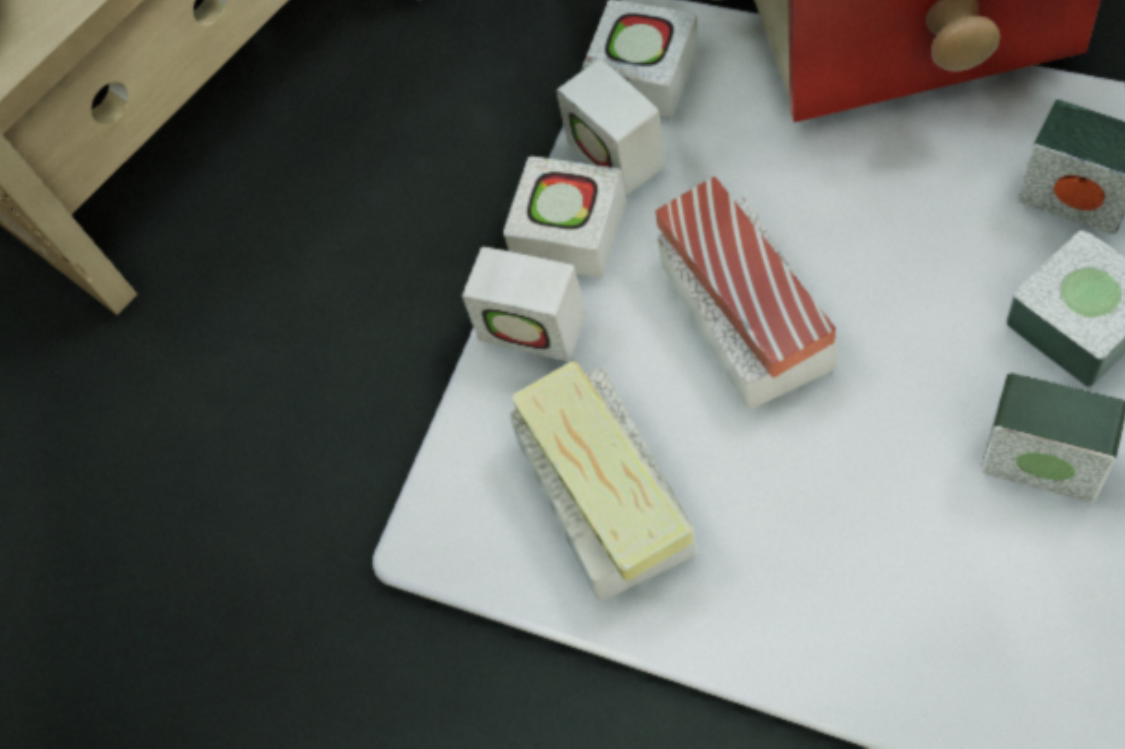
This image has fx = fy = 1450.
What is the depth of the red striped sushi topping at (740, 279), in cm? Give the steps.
Actual span: about 2.7 cm
Edges: (713, 300), (776, 253)
Apparent span = sqrt((776 - 713)^2 + (300 - 253)^2) = 79 px
Distance = focal length * actual span / apparent span = 1450 * 2.7 / 79 = 49.6 cm
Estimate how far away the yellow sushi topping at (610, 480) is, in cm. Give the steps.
Actual span: about 7.6 cm
Edges: (544, 376), (662, 560)
Apparent span = sqrt((662 - 544)^2 + (560 - 376)^2) = 219 px
Distance = focal length * actual span / apparent span = 1450 * 7.6 / 219 = 50.3 cm
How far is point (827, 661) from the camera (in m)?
0.472
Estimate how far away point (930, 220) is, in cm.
54.0
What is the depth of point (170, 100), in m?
0.556
